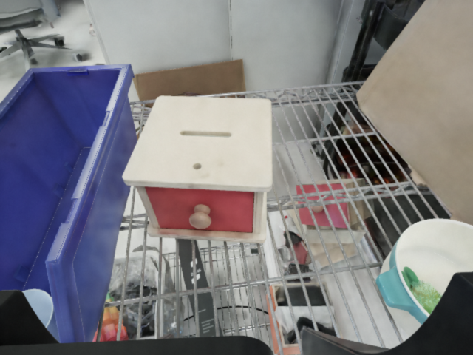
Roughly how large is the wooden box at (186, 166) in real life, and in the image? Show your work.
Actual size ≈ 15.0 cm
Edge pixels: (127, 163), (272, 171)
Size in the image = √((272 − 127)² + (171 − 163)²) = 145 px
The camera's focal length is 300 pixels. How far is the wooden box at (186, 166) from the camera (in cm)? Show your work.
Depth = focal length × actual size ÷ size in the image = 300 × 15.0 ÷ 145 = 31.0 cm
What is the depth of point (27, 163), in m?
0.366
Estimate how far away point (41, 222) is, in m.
0.374
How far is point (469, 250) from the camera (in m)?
0.324
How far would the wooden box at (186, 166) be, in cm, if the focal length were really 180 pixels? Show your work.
Depth = focal length × actual size ÷ size in the image = 180 × 15.0 ÷ 145 = 18.6 cm
